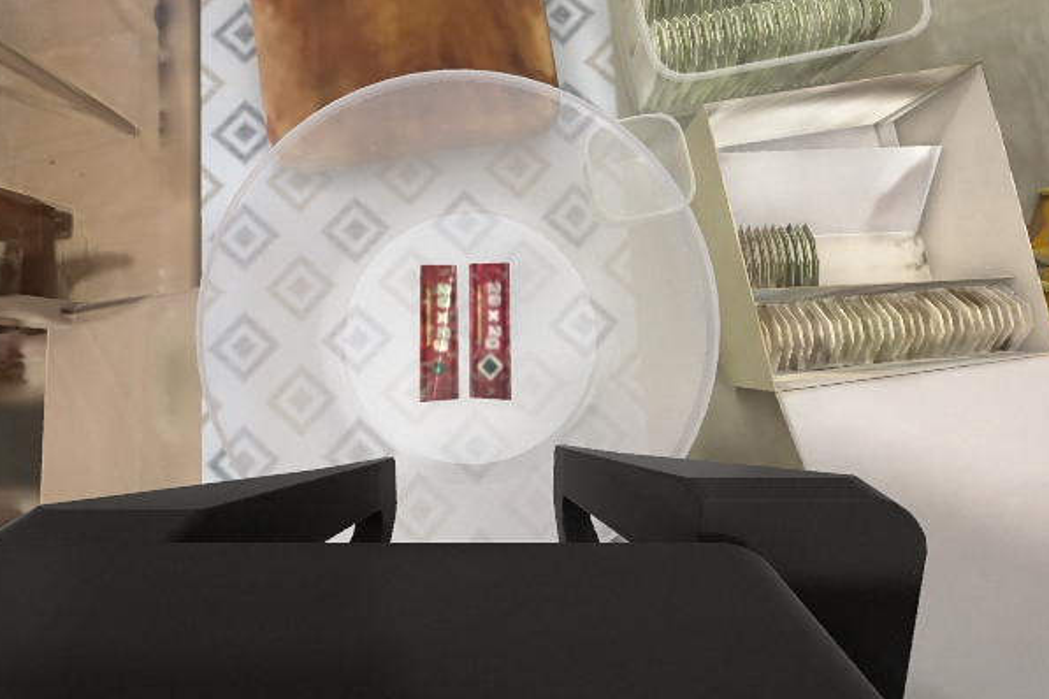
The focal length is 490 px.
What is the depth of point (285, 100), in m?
0.312
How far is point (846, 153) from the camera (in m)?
0.300
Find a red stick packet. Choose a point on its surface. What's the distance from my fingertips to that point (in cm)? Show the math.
Where the fingertips would meet: at (475, 479), depth ≈ 11.9 cm
Red stick packet: at (485, 331), depth ≈ 31.1 cm
Ahead = object depth − fingertip depth = 31.1 − 11.9 = 19.2 cm
Right of the fingertips ≈ -0.1 cm
Down from the fingertips ≈ -3.2 cm
Distance = √(ahead² + right² + down²) = √(19.2² + (-0.1)² + (-3.2)²) = 19.5 cm
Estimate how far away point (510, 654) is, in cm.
3.2
